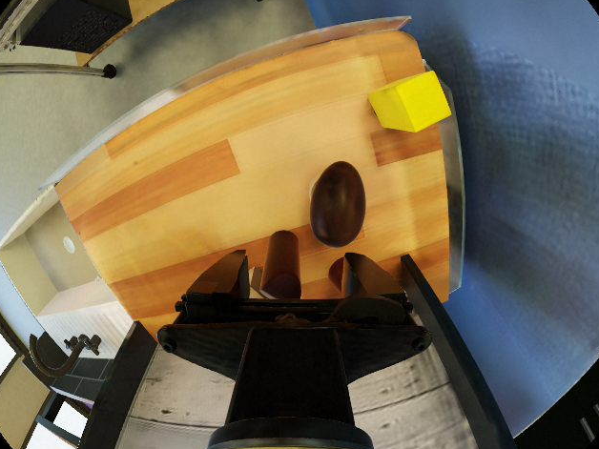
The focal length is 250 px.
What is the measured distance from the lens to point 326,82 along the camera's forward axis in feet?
0.551

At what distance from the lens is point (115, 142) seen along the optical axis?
17.8cm

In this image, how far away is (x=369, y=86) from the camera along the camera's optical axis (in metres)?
0.169

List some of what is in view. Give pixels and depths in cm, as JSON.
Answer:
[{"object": "yellow block", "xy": [430, 105], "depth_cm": 12.1}, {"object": "dark brown egg-shaped block", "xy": [340, 190], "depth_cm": 15.5}]

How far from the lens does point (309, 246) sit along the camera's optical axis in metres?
0.225

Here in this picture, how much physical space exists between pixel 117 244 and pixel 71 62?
955 millimetres

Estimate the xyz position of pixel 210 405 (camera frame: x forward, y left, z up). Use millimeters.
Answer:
(186, 85, -173)

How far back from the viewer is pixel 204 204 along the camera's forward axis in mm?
206

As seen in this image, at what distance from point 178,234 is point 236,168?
0.086 metres

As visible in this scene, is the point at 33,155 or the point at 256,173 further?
the point at 33,155

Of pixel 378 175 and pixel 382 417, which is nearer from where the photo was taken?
pixel 382 417

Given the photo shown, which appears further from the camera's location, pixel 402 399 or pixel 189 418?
pixel 189 418

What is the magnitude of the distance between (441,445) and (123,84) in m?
1.022

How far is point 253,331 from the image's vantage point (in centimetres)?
7.4

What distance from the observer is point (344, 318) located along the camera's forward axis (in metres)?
0.084

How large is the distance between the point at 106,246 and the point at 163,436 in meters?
0.208

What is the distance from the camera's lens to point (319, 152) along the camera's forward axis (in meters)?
0.191

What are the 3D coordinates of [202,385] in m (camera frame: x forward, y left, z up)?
(0.210, 0.100, -0.167)
